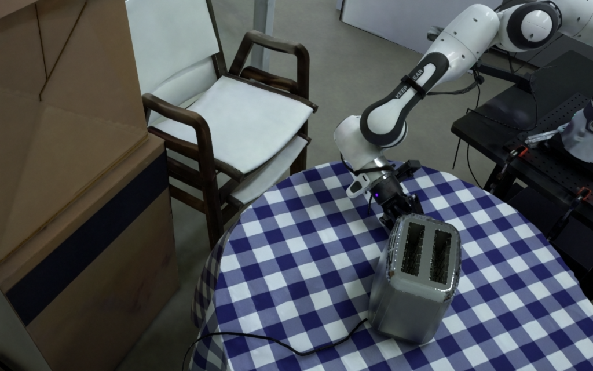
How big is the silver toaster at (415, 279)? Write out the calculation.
True size ~ 27.4 cm
Edge pixels: (397, 339), (435, 219)
Size in the image = sqrt((435 - 397)**2 + (339 - 219)**2) = 126 px
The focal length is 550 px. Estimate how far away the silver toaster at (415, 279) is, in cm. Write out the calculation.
Depth = focal length * true size / size in the image = 550 * 27.4 / 126 = 119.6 cm
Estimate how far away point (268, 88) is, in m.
2.02
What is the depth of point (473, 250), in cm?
140.3
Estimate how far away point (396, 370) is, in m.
1.16
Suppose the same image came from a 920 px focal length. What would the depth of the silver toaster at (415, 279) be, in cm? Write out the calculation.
Depth = focal length * true size / size in the image = 920 * 27.4 / 126 = 200.1 cm
